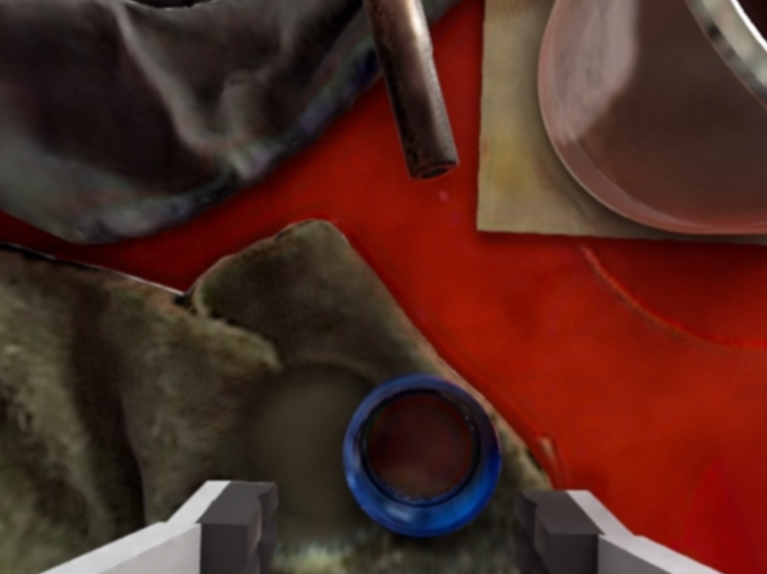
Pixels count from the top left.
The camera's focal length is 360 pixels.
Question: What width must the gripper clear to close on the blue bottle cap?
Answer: around 41 mm

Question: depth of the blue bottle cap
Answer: around 101 mm

